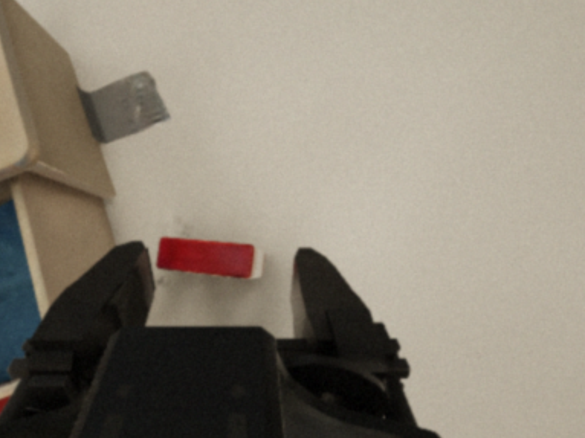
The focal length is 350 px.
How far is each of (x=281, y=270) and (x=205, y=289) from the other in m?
0.056

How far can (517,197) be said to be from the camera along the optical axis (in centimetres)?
25.5

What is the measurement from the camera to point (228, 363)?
5.2cm

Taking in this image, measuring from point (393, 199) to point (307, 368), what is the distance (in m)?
0.196

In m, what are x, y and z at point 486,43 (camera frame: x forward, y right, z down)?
(0.271, 0.134, -0.124)

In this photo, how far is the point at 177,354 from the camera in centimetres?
5.2

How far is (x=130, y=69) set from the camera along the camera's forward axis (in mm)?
268

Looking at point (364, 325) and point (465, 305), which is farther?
point (465, 305)

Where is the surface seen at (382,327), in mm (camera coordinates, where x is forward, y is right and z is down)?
(100, 23, 30)

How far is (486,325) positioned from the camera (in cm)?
24.3

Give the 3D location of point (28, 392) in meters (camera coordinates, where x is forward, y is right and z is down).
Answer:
(0.077, -0.064, 0.042)

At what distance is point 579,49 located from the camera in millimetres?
270

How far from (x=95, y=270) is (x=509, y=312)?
246 mm

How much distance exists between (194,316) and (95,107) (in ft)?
0.601

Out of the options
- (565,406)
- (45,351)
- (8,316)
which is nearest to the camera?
(45,351)

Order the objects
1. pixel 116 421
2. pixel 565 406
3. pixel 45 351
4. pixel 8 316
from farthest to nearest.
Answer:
1. pixel 565 406
2. pixel 8 316
3. pixel 45 351
4. pixel 116 421

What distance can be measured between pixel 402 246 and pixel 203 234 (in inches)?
5.42

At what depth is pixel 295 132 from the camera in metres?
0.261

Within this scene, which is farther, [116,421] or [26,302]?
[26,302]

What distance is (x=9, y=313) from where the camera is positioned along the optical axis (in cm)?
20.2

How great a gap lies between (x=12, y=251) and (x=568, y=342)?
349 mm

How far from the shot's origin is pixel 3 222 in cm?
19.1

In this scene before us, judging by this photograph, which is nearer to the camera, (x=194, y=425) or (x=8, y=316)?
(x=194, y=425)
